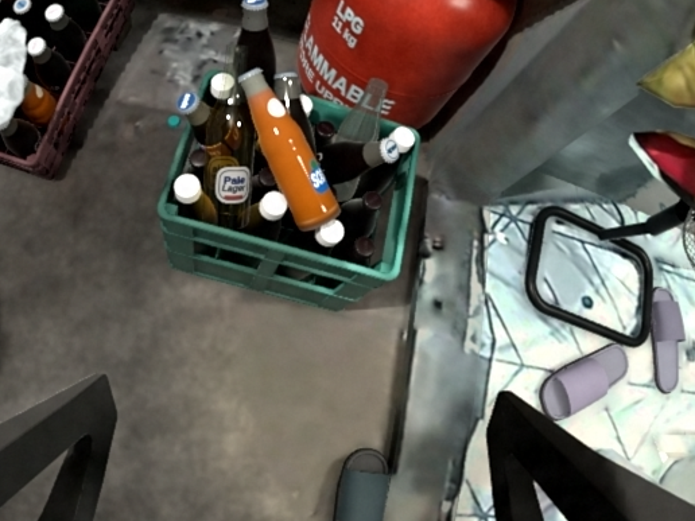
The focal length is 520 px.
Which one is more in the foreground, the pink crate seen at (51, 158) or the orange drink bottle seen at (291, 158)? Answer in a sentence. -> The nearer one is the orange drink bottle.
Roughly how much farther back than the point at (111, 517) is the point at (664, 463)? Answer in a sentence. -> It's 28.6 cm farther away.
Along the viewing direction, how far away is the point at (505, 82)? Tell me briefly. -> Around 74.4 cm.
How far off is the green crate seen at (266, 283) from whoever took this picture? Tell me briefly. -> Roughly 79.9 cm from the viewpoint.
Okay, the point at (536, 418) versus the point at (462, 45): which one's closer to the camera? Tell me briefly. -> Going with the point at (536, 418).
What's the distance to the point at (103, 92) from the camera position? Tell me briefly. -> 87.1 cm from the camera.
Give me the range from the camera to the point at (286, 373). Tell me briefly. -> Roughly 83.9 cm from the viewpoint.
Estimate the real-world distance between the green crate seen at (266, 283) and the orange drink bottle seen at (291, 158). Tell me briefly. -> Close to 27.7 cm.
